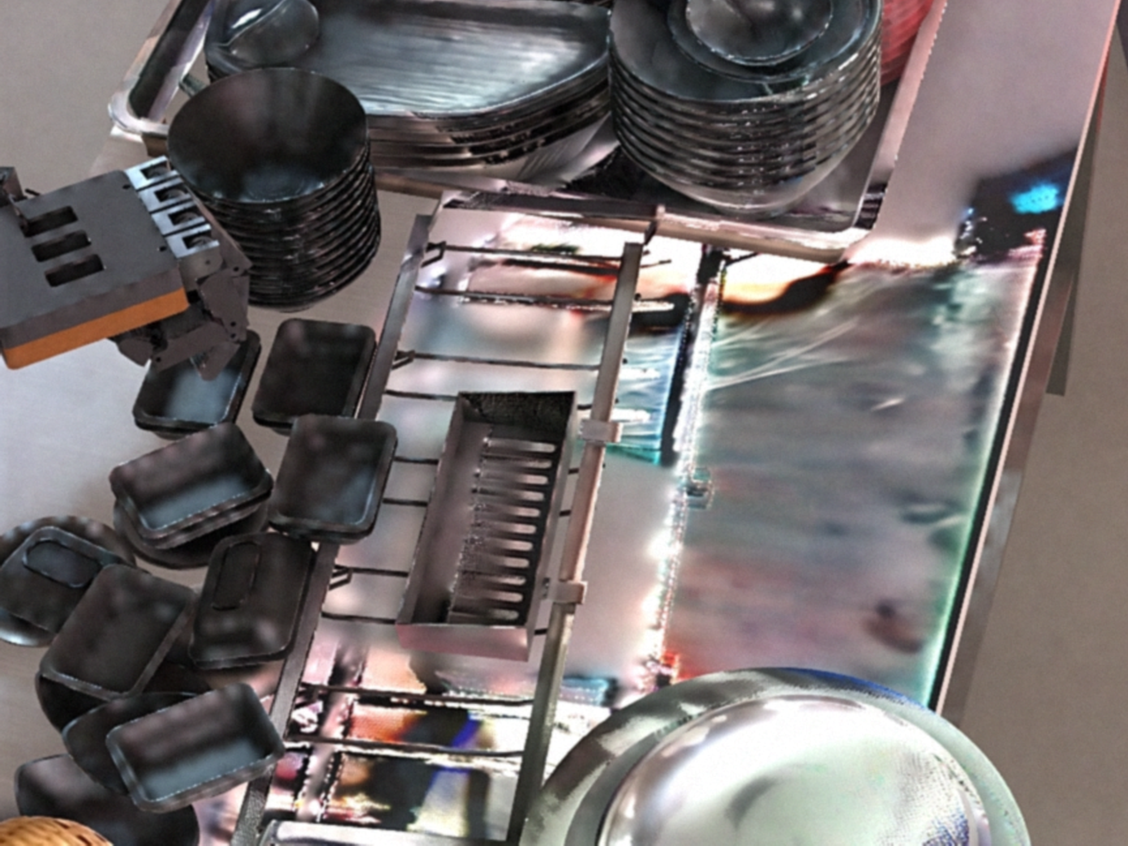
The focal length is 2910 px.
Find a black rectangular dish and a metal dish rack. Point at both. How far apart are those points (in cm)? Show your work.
Black rectangular dish: at (213, 735), depth ≈ 173.9 cm
Metal dish rack: at (549, 668), depth ≈ 178.8 cm
Offset in the image plane ≈ 20.2 cm
Depth offset = 178.8 − 173.9 = 4.9 cm
Straight-line distance = √(offset in the image plane² + depth offset²) = √(20.2² + 4.9²) = 20.8 cm
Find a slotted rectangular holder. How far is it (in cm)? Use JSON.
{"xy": [490, 460], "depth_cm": 194.3}
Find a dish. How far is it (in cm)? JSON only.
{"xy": [290, 386], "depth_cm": 199.1}
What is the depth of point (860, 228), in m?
2.051
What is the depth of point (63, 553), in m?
1.857
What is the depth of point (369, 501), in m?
1.846
